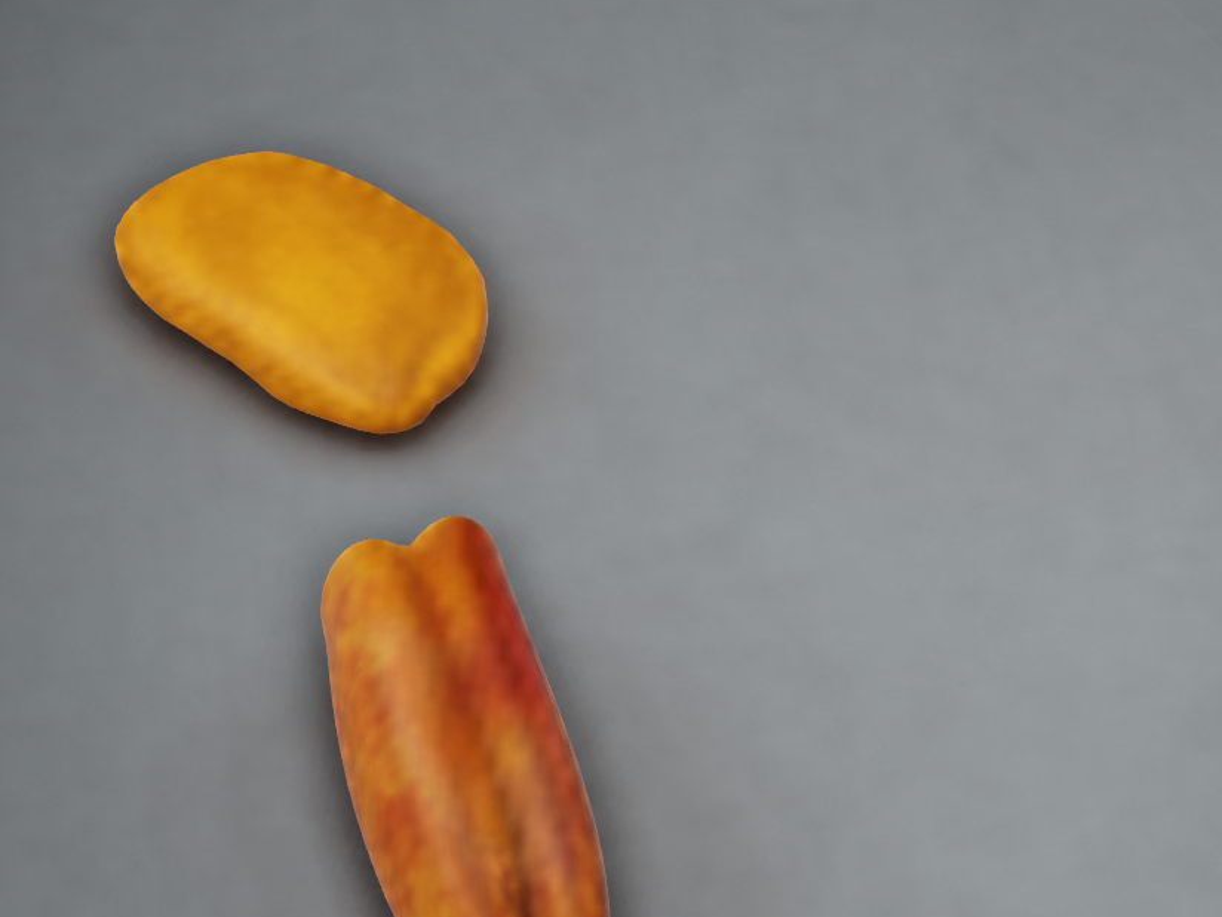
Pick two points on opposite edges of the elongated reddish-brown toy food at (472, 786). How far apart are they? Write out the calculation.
Physical size ≈ 2.3 cm
Endpoints: (359, 825), (573, 753)
Apparent size = √((573 − 359)² + (825 − 753)²) = 226 px
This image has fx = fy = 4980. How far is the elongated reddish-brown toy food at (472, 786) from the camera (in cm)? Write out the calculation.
Depth = focal length × physical size / apparent size = 4980 × 2.3 / 226 = 50.7 cm
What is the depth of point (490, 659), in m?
0.524
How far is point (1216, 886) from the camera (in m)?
0.538
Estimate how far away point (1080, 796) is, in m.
0.546
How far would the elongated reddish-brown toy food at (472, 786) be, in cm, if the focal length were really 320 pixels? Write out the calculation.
Depth = focal length × physical size / apparent size = 320 × 2.3 / 226 = 3.3 cm
